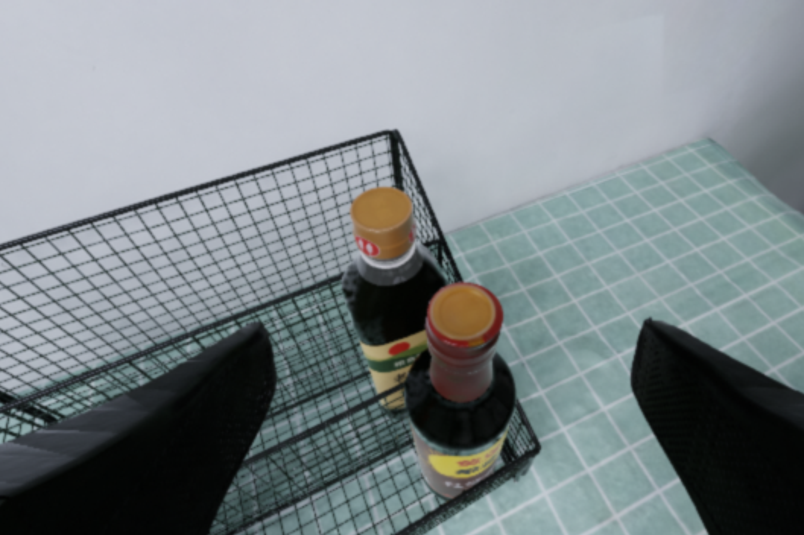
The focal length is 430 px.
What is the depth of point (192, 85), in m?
0.320
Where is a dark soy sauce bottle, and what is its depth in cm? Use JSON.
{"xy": [453, 376], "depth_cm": 19.5}
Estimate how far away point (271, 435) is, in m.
0.418
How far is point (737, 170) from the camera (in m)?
0.667
